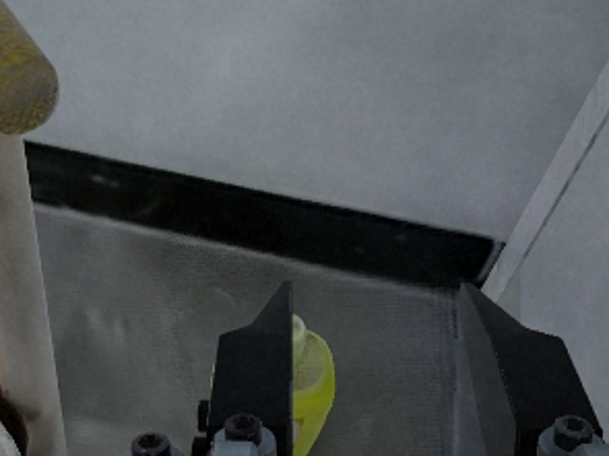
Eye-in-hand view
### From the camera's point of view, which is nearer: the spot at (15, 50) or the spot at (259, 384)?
spot at (259, 384)

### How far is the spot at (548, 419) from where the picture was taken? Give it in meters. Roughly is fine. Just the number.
0.16

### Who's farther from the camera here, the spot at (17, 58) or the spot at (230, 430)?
spot at (17, 58)

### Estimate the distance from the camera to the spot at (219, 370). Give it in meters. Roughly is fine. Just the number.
0.17

